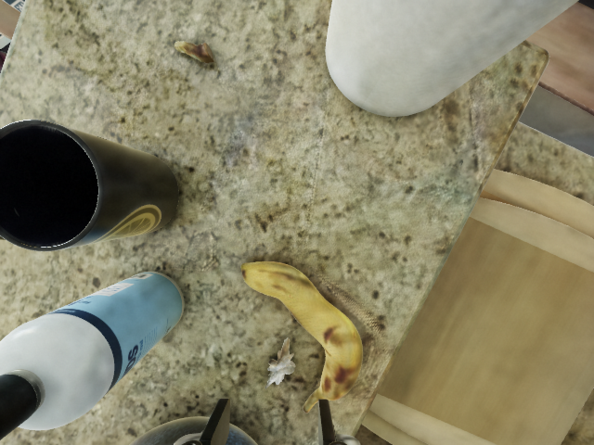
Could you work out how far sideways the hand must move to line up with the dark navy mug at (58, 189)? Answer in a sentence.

Measured sideways from the fingers, the position of the dark navy mug at (58, 189) is 18.7 centimeters to the left.

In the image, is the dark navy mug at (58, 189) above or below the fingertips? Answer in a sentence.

The dark navy mug at (58, 189) appears above the fingertips in the image.

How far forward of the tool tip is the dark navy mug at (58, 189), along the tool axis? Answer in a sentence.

The along-axis distance from the fingertips to the dark navy mug at (58, 189) works out to 3.1 centimeters.

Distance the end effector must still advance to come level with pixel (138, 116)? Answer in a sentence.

In the gripper's forward direction, the gap from the tips to pixel (138, 116) measures 6.1 centimeters.

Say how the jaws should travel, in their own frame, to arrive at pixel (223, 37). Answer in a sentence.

In the end effector's frame, the offset from the fingertips to pixel (223, 37) is 5.8 centimeters to the left, 31.1 centimeters up and 4.5 centimeters forward.

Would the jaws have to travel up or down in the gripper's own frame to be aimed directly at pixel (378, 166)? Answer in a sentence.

In the gripper's frame, pointing straight at pixel (378, 166) requires the gripper to move up.

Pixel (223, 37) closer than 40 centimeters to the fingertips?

Yep

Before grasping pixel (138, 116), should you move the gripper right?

Nope

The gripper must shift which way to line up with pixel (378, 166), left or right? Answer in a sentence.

Measured against the claw, pixel (378, 166) lies right.

